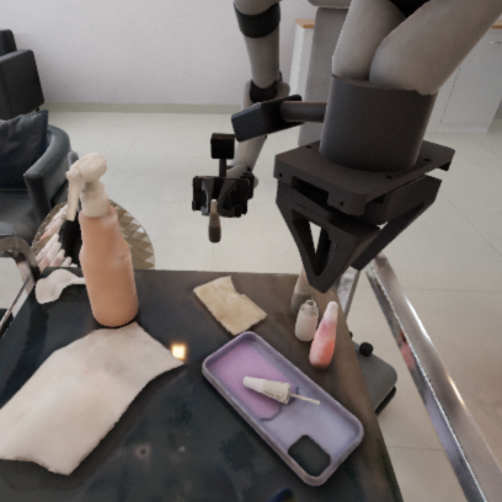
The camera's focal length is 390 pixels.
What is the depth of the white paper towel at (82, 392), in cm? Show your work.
Real size ≈ 17.5 cm
Edges: (13, 460), (145, 332)
Size in pixels = sqrt((145 - 13)^2 + (460 - 332)^2) = 184 px
Depth = focal length * real size / size in pixels = 390 * 17.5 / 184 = 37.1 cm
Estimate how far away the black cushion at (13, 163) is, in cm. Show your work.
Real size ≈ 28.0 cm
Edges: (9, 120), (16, 189)
Size in pixels = sqrt((16 - 9)^2 + (189 - 120)^2) = 69 px
Depth = focal length * real size / size in pixels = 390 * 28.0 / 69 = 158.3 cm
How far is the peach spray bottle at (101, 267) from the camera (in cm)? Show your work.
Real size ≈ 5.3 cm
Edges: (82, 271), (131, 263)
Size in pixels = sqrt((131 - 82)^2 + (271 - 263)^2) = 50 px
Depth = focal length * real size / size in pixels = 390 * 5.3 / 50 = 41.3 cm
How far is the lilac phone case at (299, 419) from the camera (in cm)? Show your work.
Real size ≈ 15.6 cm
Edges: (225, 344), (341, 461)
Size in pixels = sqrt((341 - 225)^2 + (461 - 344)^2) = 165 px
Depth = focal length * real size / size in pixels = 390 * 15.6 / 165 = 36.9 cm
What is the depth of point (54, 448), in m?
0.326
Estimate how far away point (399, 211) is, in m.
0.232
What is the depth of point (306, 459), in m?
0.339
